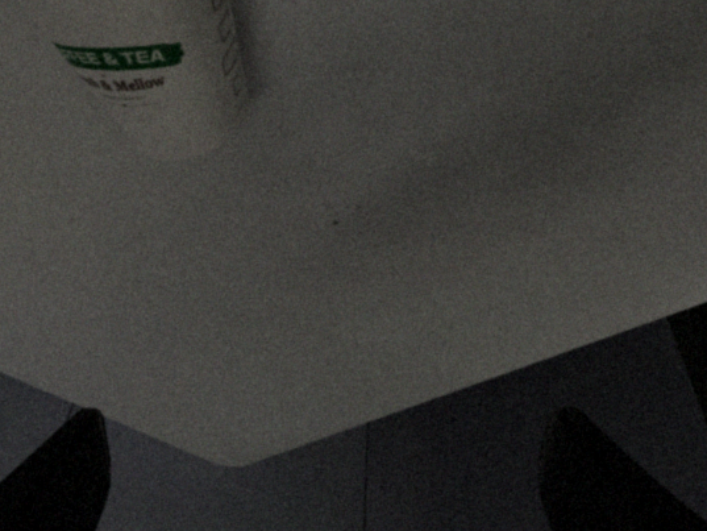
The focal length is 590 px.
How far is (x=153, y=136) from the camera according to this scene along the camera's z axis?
24.0 centimetres

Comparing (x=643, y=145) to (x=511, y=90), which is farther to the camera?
(x=643, y=145)

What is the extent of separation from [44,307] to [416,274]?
0.286 m

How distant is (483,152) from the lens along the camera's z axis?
314 millimetres

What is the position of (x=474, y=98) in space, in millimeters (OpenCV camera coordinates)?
(59, -82, 289)

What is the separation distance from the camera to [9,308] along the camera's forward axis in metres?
0.446

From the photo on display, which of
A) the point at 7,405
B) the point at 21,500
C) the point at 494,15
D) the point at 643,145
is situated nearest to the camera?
the point at 21,500

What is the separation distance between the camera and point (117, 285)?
1.366 feet

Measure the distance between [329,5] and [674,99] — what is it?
0.170 metres

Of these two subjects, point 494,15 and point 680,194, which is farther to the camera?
point 680,194

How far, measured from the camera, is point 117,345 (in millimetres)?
479

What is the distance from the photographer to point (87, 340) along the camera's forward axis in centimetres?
47.5

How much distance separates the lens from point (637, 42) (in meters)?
0.265

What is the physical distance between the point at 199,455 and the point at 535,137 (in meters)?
0.507

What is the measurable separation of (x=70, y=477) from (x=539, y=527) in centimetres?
64.0

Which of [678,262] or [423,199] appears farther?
[678,262]

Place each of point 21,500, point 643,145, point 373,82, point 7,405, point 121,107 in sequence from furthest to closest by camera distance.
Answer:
point 7,405 → point 643,145 → point 373,82 → point 121,107 → point 21,500

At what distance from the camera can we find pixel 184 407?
0.557 meters

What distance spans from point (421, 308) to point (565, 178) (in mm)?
141

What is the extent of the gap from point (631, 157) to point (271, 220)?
204 mm

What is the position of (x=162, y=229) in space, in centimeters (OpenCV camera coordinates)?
(-12.3, -2.3, 37.0)

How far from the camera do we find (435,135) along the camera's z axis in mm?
307

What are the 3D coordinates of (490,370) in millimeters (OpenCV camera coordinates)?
(110, 85, 479)
